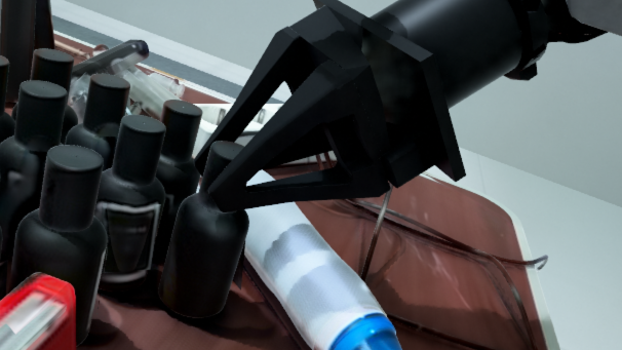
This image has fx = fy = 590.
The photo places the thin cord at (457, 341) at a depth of 13.6 inches.
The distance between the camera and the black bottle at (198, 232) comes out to 10.5 inches.
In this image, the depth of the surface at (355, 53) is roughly 10.0 inches.
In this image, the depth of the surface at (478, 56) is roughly 10.4 inches.
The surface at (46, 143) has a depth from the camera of 10.7 inches.
